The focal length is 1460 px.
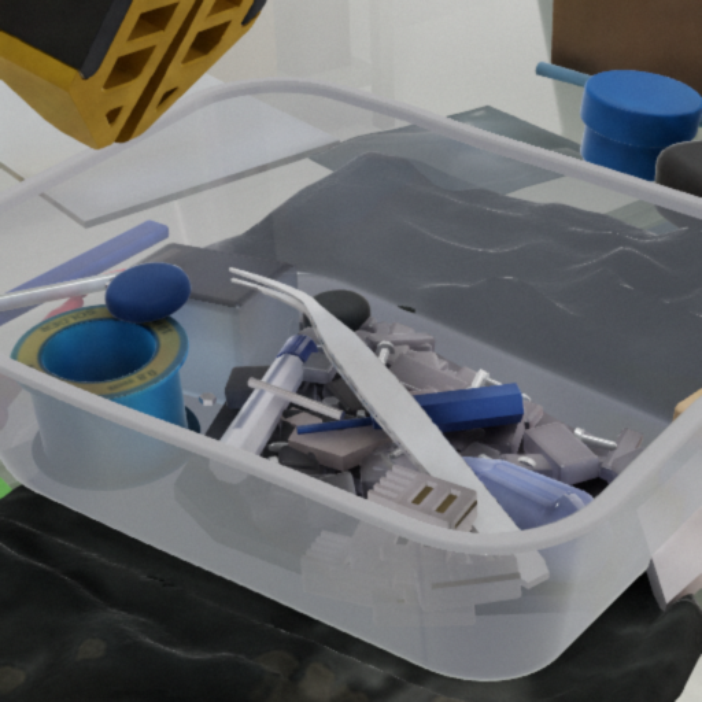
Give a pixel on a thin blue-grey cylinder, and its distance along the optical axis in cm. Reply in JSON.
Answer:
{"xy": [562, 74], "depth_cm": 55.3}

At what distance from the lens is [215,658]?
27.5 centimetres

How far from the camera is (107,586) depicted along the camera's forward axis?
297 mm

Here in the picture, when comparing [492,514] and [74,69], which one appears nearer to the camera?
[74,69]

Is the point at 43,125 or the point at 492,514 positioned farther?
the point at 43,125

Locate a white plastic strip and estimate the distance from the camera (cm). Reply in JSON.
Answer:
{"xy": [439, 453], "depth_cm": 30.2}

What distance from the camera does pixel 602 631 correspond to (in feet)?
0.93

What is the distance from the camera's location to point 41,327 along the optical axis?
34.2 centimetres

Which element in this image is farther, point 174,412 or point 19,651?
point 174,412

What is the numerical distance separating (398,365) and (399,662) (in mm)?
88

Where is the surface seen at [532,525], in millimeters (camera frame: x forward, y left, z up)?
(287, -36, -34)

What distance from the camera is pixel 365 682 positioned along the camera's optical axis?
26.9cm

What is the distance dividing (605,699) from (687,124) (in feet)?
0.81

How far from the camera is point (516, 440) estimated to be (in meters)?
0.32

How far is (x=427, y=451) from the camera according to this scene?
0.993 ft

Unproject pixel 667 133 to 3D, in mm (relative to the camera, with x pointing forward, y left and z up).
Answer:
(462, -100, 69)

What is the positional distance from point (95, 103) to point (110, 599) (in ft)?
0.33

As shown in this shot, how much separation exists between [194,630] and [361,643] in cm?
3.3

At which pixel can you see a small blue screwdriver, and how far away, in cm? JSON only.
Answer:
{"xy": [488, 412], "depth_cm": 32.1}

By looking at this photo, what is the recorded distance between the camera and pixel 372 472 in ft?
1.02
